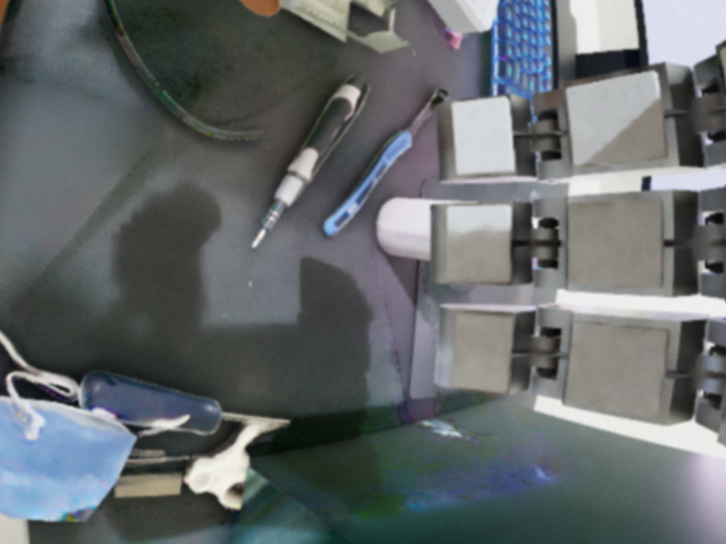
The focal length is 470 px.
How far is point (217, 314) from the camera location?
0.288 m

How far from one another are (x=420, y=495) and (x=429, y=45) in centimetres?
38.3

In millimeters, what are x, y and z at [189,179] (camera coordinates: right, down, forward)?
(-101, -54, 261)

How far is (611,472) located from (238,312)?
1.176 ft

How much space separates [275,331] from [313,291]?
0.042m

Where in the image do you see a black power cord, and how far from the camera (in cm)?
(120, 35), 20.9 cm

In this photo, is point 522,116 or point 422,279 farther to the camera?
point 422,279

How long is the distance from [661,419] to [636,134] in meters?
0.083

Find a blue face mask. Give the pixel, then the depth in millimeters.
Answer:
[54, 479], 195 millimeters

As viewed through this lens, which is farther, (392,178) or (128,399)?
(392,178)

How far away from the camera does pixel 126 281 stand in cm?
24.1

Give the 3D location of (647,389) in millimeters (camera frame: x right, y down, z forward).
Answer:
(84, 36, 121)

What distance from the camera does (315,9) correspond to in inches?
11.64

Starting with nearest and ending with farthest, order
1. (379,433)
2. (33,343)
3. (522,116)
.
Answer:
(522,116), (33,343), (379,433)

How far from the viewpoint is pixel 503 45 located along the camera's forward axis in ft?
1.532

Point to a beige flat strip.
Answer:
[150,484]

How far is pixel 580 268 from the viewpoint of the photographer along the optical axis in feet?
0.464

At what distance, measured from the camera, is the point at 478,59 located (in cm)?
47.7

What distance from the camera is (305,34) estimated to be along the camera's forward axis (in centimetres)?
30.5

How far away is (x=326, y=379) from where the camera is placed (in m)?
0.368
